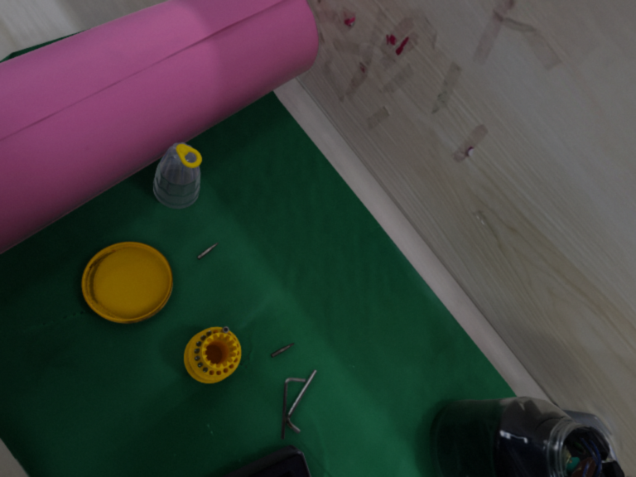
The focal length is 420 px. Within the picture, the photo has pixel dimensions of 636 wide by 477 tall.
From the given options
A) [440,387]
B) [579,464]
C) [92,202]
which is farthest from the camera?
[440,387]

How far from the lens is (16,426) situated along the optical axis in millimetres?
345

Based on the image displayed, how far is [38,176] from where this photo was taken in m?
0.324

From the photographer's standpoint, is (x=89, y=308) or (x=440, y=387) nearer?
(x=89, y=308)

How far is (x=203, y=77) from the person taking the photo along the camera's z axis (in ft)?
1.315

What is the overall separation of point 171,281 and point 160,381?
0.310 feet

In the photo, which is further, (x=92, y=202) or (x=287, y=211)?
(x=287, y=211)

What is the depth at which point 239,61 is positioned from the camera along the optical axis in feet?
1.394

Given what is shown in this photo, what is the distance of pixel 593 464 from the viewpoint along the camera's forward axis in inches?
13.95

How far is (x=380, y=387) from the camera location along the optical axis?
18.57 inches

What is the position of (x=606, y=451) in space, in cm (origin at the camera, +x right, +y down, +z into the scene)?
(25.1, 18.6, 36.4)

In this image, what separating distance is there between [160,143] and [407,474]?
0.426m

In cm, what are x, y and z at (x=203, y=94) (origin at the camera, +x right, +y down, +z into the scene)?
(-11.1, -13.9, 40.4)

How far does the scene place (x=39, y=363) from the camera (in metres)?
0.364

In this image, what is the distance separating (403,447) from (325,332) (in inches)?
5.93

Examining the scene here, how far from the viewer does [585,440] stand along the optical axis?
365 mm

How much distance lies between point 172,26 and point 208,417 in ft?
1.208
